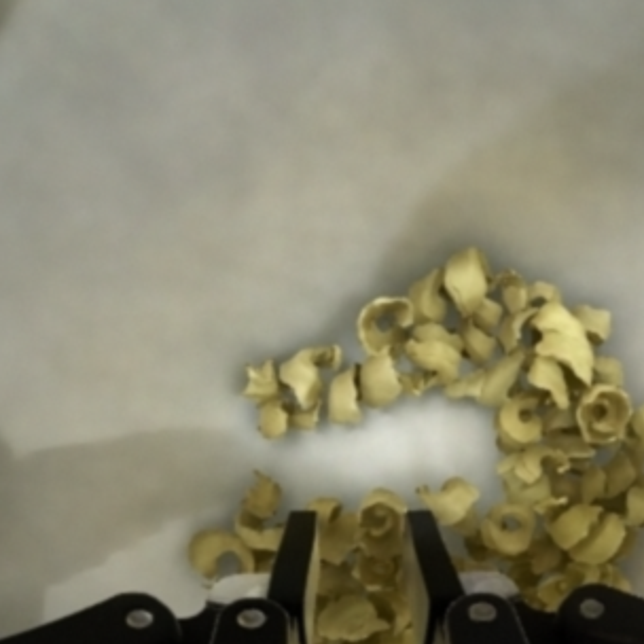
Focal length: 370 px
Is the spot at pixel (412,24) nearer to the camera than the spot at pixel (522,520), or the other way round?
spot at pixel (412,24)
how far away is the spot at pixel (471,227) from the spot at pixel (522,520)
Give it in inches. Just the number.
3.9
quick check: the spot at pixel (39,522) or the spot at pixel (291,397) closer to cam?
spot at pixel (39,522)
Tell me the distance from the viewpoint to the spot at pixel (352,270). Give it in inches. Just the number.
4.5
